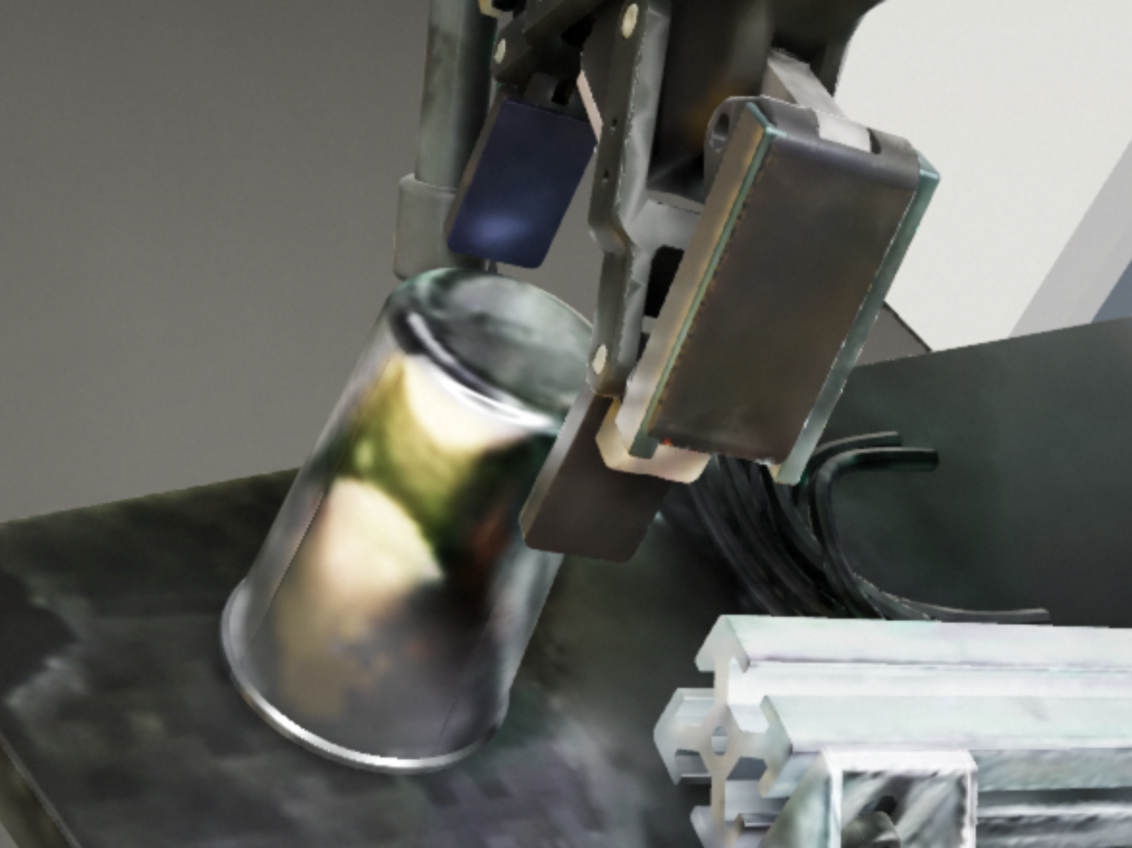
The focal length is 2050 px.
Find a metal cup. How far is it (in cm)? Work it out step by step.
Location: (350, 581)
Opposite edges: (316, 753), (557, 298)
Apparent span = sqrt((557 - 316)^2 + (753 - 298)^2) = 515 px
Actual span: about 10.6 cm
Depth = focal length * actual span / apparent span = 2050 * 10.6 / 515 = 42.2 cm
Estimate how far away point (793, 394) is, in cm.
33.1
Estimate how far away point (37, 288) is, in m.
1.670
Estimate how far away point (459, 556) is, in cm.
40.0
